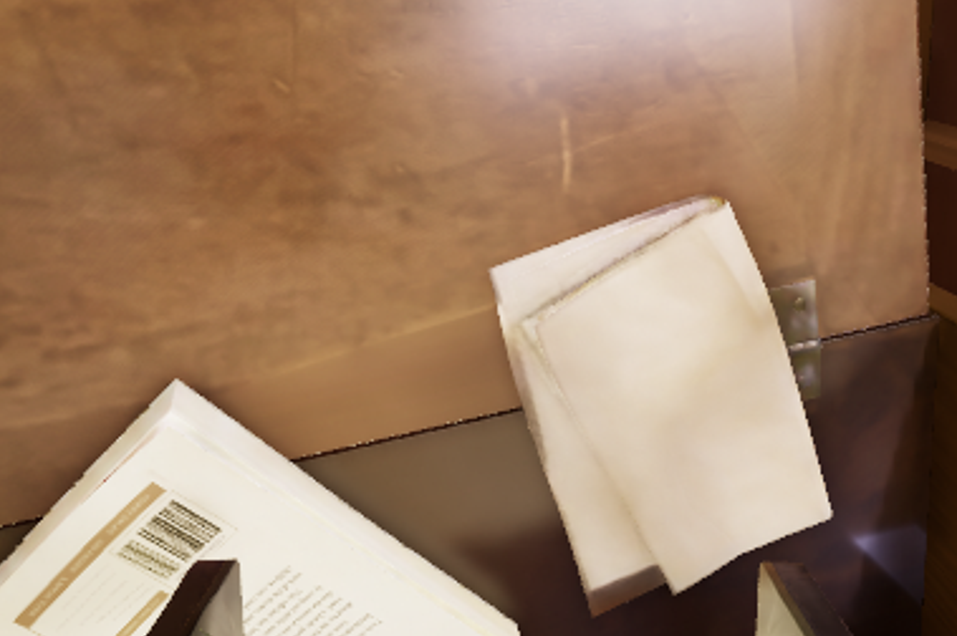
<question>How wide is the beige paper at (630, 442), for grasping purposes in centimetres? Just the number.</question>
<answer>11.8</answer>
